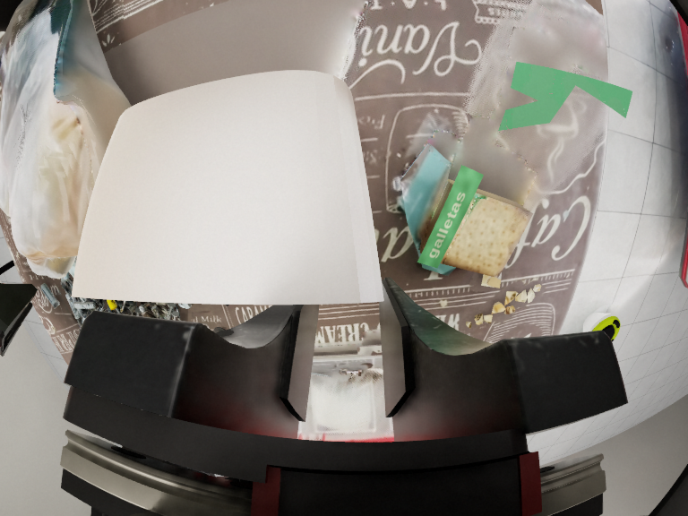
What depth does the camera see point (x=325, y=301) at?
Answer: The distance between the lens and point (x=325, y=301) is 88 mm.
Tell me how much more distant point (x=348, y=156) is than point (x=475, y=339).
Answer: The front-to-back separation from point (x=475, y=339) back to point (x=348, y=156) is 35 mm.
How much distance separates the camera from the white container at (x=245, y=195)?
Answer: In camera coordinates, the white container at (x=245, y=195) has a depth of 94 mm.
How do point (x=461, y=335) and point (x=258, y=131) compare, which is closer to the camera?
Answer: Looking at point (x=461, y=335) and point (x=258, y=131), the camera sits closer to point (x=461, y=335).
